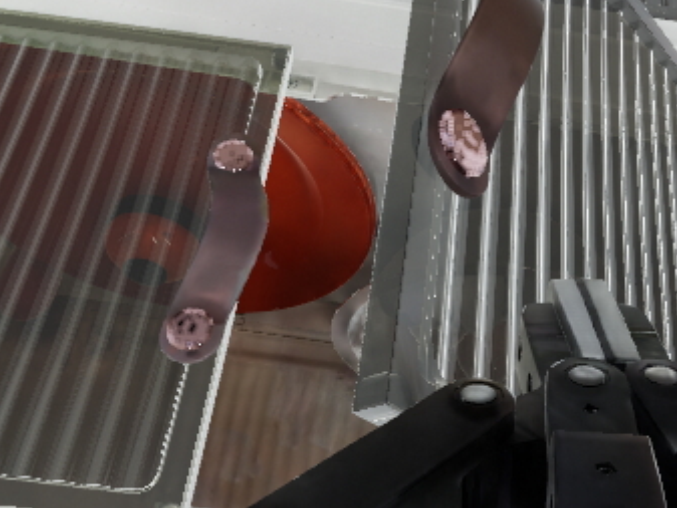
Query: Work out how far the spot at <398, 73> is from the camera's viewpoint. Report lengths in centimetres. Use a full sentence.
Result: Measured from the camera, the spot at <398, 73> is 34.9 centimetres away.
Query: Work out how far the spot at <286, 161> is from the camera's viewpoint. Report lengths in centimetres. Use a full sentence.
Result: Measured from the camera, the spot at <286, 161> is 46.7 centimetres away.
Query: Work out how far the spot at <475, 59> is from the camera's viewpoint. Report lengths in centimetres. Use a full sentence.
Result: Measured from the camera, the spot at <475, 59> is 17.4 centimetres away.
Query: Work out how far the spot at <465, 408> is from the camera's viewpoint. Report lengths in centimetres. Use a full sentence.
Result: Measured from the camera, the spot at <465, 408> is 11.5 centimetres away.
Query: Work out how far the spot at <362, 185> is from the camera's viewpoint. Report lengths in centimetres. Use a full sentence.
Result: Measured from the camera, the spot at <362, 185> is 43.7 centimetres away.
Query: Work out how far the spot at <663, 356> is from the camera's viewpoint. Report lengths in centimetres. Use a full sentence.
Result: Measured from the camera, the spot at <663, 356> is 13.7 centimetres away.
